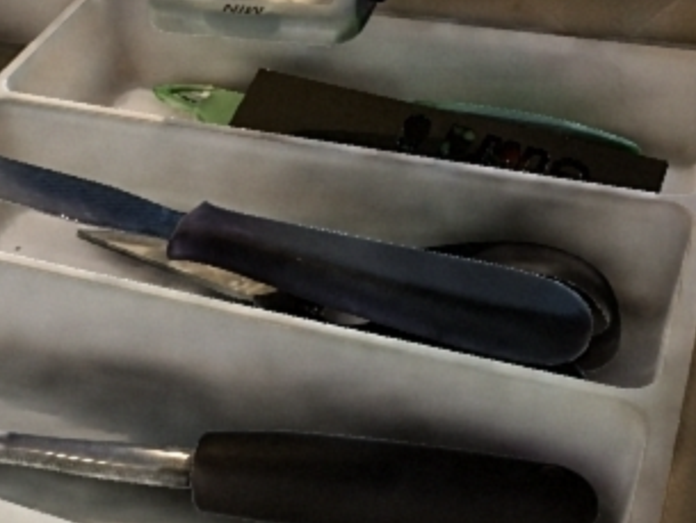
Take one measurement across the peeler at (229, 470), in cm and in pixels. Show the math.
Real span: about 2.4 cm
Endpoints: (225, 515), (233, 429)
Span in pixels = sqrt((233 - 225)^2 + (515 - 429)^2) = 86 px
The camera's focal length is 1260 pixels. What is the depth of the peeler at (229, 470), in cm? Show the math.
Depth = focal length * real span / span in pixels = 1260 * 2.4 / 86 = 35.2 cm
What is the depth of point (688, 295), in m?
0.362
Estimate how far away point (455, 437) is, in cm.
36.1
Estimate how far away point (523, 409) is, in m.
0.346
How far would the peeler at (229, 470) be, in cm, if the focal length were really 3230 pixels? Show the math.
Depth = focal length * real span / span in pixels = 3230 * 2.4 / 86 = 90.1 cm
